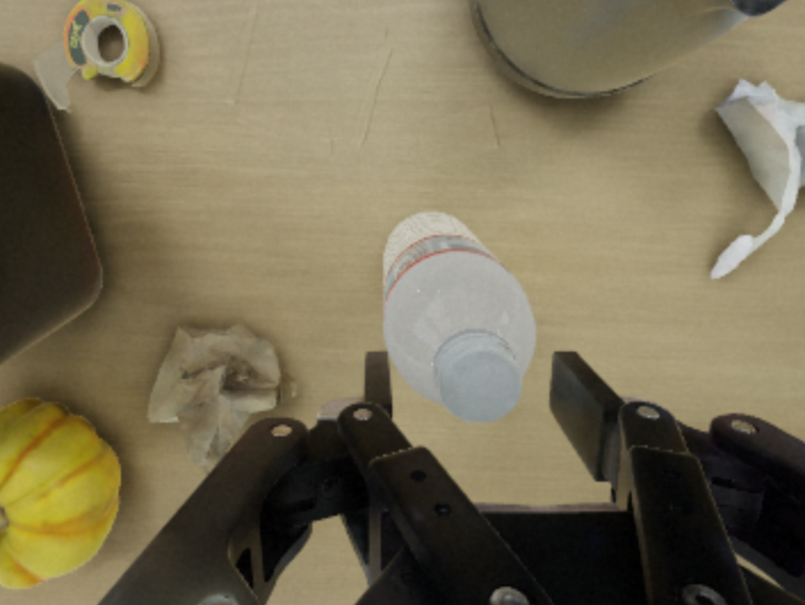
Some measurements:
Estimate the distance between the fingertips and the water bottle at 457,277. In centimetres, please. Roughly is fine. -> 4 centimeters
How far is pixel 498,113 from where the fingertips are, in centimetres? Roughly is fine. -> 21 centimeters
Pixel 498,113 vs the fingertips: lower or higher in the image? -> higher
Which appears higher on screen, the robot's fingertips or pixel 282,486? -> the robot's fingertips
